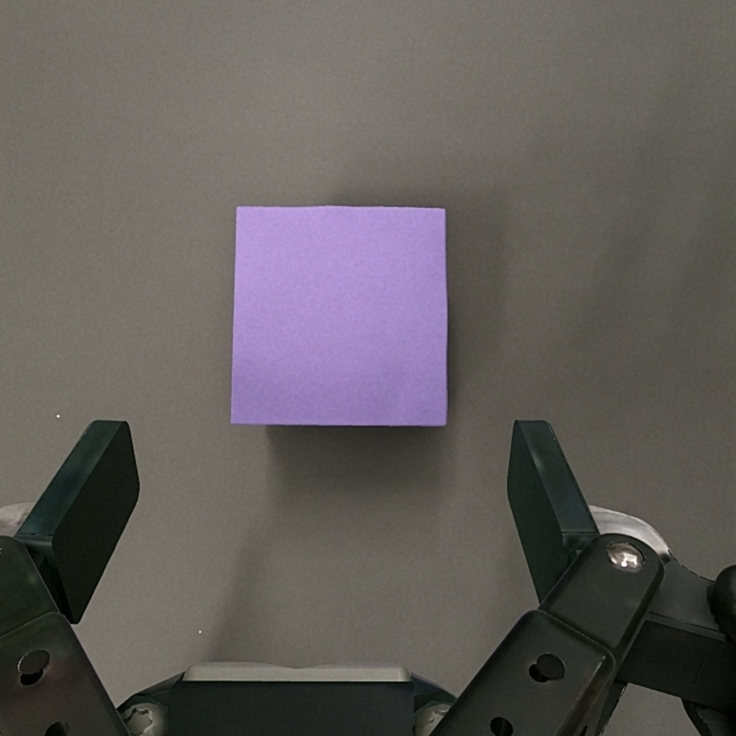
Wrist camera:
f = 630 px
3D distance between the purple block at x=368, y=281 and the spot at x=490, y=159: 0.097 metres
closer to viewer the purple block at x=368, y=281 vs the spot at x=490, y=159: The purple block at x=368, y=281
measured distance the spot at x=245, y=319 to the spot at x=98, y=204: 0.106 metres
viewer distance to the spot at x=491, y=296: 0.237 metres
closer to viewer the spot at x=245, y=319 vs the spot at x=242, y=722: The spot at x=242, y=722
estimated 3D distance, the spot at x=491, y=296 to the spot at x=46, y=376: 0.169 metres
